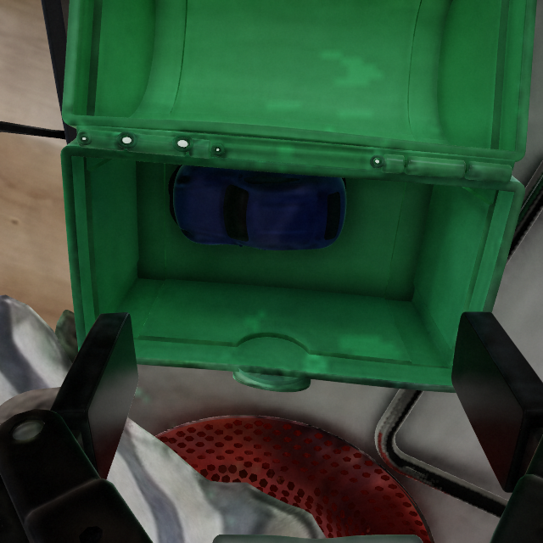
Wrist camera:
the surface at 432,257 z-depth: 22.7 cm.
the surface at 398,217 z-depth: 23.2 cm.
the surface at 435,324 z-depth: 22.5 cm.
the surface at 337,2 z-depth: 19.7 cm.
